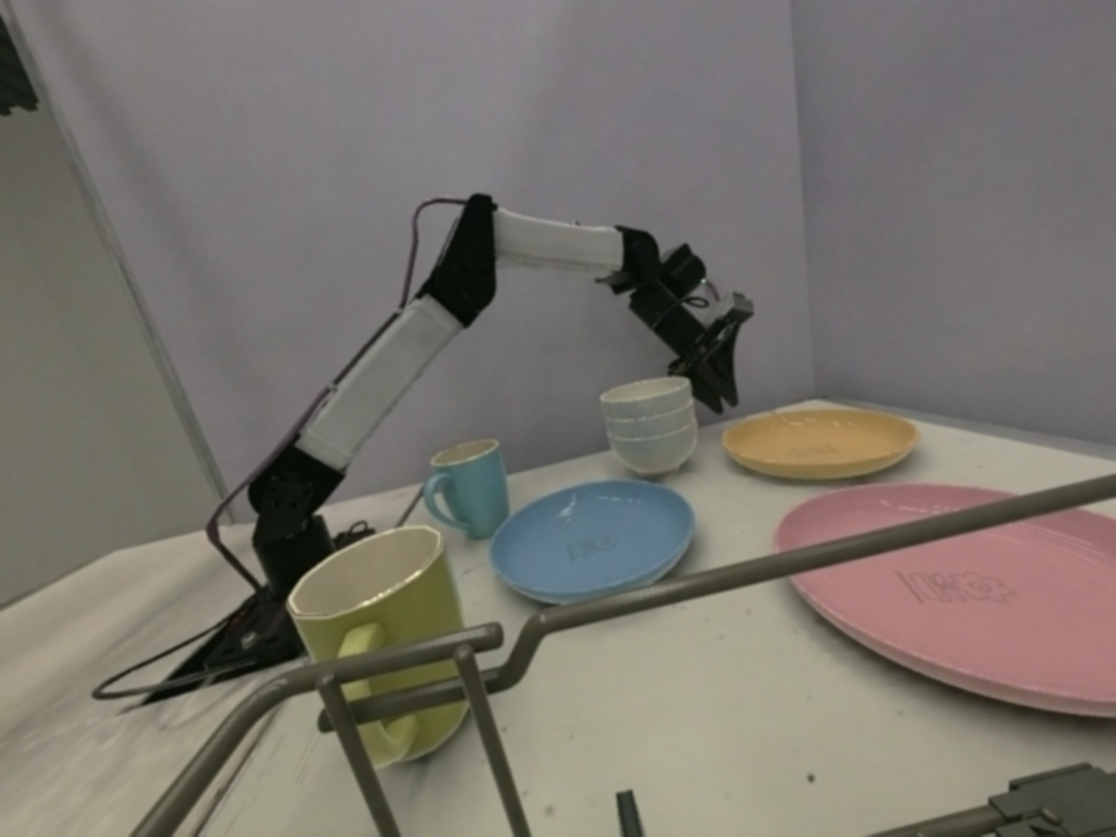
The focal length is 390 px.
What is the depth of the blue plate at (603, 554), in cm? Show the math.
Physical size ≈ 19.5 cm
Edges: (491, 563), (694, 515)
Size in the image = √((694 − 491)² + (563 − 515)²) = 209 px
Distance from the camera = focal length × physical size ÷ size in the image = 390 × 19.5 ÷ 209 = 36.4 cm
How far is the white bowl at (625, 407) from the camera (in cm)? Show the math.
Physical size ≈ 11.2 cm
Edges: (601, 408), (691, 390)
Size in the image = √((691 − 601)² + (408 − 390)²) = 92 px
Distance from the camera = focal length × physical size ÷ size in the image = 390 × 11.2 ÷ 92 = 47.5 cm
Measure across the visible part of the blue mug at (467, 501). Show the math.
Physical size ≈ 11.8 cm
Edges: (456, 446), (475, 540)
Size in the image = √((475 − 456)² + (540 − 446)²) = 96 px
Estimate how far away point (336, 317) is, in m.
0.624
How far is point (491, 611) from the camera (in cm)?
32.9
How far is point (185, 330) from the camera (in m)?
0.606
